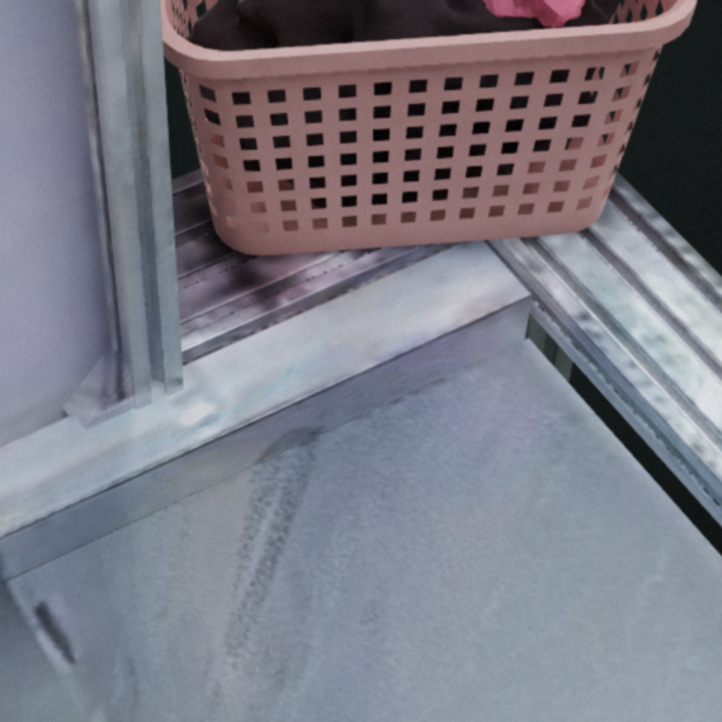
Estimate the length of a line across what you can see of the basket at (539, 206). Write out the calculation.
True size ≈ 23.3 cm
Edges: (191, 127), (633, 127)
Size in pixels = 633 − 191 = 442 px
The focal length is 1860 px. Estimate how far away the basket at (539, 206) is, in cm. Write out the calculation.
Depth = focal length × true size / size in pixels = 1860 × 23.3 / 442 = 98.0 cm
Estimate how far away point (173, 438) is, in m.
0.981
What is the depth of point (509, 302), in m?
1.031
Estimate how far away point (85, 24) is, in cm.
80.4
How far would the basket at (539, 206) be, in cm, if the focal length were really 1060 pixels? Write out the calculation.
Depth = focal length × true size / size in pixels = 1060 × 23.3 / 442 = 55.9 cm
